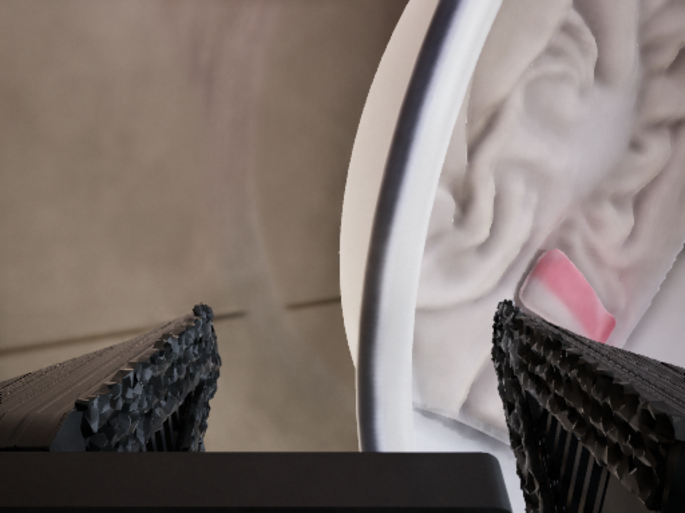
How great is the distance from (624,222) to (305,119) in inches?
7.42

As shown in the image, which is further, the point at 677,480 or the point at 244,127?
the point at 244,127

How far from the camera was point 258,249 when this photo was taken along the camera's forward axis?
26.7 cm

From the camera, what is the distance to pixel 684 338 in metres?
0.403

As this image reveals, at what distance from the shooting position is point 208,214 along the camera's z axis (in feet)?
0.819

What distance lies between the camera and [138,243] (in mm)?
238

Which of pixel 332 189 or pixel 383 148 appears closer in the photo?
pixel 383 148

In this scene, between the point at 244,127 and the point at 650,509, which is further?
the point at 244,127

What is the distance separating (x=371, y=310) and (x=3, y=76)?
0.129 meters

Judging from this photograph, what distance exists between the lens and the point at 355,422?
32.8 cm

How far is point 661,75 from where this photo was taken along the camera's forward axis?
335 millimetres

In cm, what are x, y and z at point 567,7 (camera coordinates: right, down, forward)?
(9.0, -10.0, 27.8)

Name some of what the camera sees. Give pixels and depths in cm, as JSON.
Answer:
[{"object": "pink bar", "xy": [566, 306], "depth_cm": 34.2}]

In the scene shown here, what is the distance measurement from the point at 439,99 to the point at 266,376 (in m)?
0.171

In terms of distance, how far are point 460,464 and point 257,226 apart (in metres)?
0.196

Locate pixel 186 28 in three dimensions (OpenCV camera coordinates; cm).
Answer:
(-5.0, -7.4, 22.5)

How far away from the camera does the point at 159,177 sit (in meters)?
0.235

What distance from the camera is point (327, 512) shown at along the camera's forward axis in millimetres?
70
